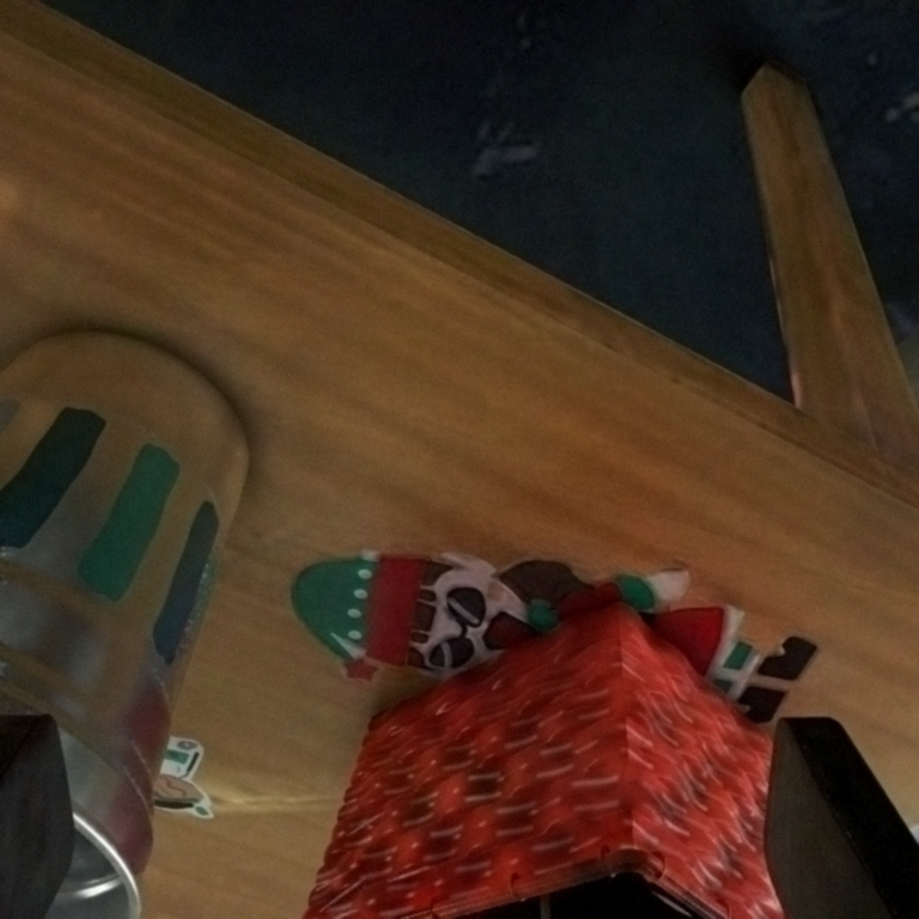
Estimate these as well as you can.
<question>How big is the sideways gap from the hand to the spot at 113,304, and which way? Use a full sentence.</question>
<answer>The lateral shift required before the jaws line up with the spot at 113,304 is 0.082 meters to the left.</answer>
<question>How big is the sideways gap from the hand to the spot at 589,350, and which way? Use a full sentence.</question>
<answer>The lateral shift required before the jaws line up with the spot at 589,350 is 0.037 meters to the right.</answer>
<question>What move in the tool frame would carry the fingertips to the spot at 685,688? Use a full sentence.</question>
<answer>Measured from the fingertips in the gripper's frame, the spot at 685,688 lies 0.075 meters to the right, 0.088 meters down and 0.142 meters forward.</answer>
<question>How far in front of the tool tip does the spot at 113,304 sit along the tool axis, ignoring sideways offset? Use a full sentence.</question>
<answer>Moving straight along its axis, the tool tip reaches the level of the spot at 113,304 after 0.130 meters.</answer>
